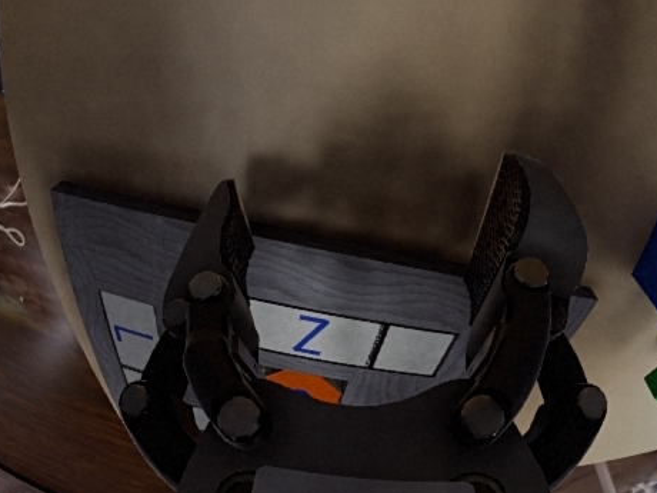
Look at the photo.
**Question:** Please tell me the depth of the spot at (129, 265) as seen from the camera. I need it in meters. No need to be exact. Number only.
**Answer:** 0.15

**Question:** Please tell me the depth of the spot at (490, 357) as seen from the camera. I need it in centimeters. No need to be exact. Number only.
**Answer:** 7

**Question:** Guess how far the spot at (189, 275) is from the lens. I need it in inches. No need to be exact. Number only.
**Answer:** 4

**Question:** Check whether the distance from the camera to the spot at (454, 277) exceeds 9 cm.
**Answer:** yep

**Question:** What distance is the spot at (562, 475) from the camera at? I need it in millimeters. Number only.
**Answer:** 60

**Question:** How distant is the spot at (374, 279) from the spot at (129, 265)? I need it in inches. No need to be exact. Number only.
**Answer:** 4

